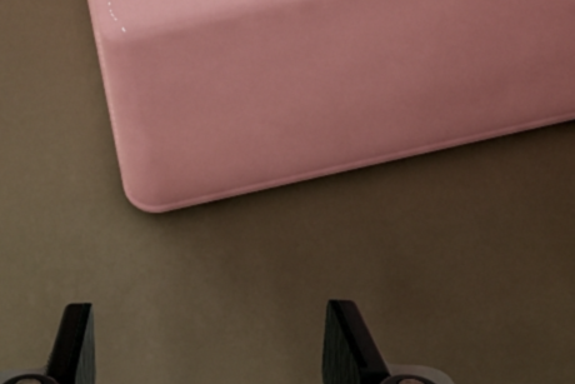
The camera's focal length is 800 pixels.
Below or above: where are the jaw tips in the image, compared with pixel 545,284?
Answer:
below
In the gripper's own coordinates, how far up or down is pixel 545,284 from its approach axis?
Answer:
28 mm down
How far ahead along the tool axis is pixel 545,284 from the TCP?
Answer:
about 93 mm
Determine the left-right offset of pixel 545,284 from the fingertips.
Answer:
126 mm right
